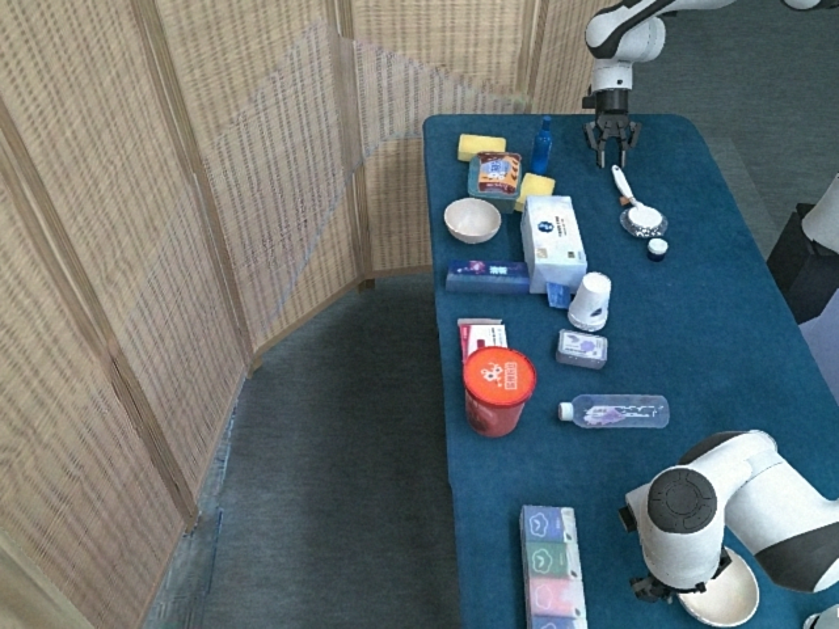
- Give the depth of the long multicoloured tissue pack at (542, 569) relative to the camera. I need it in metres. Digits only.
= 1.05
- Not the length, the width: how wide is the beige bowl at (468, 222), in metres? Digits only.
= 0.12
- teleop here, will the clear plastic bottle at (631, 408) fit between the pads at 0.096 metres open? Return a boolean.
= True
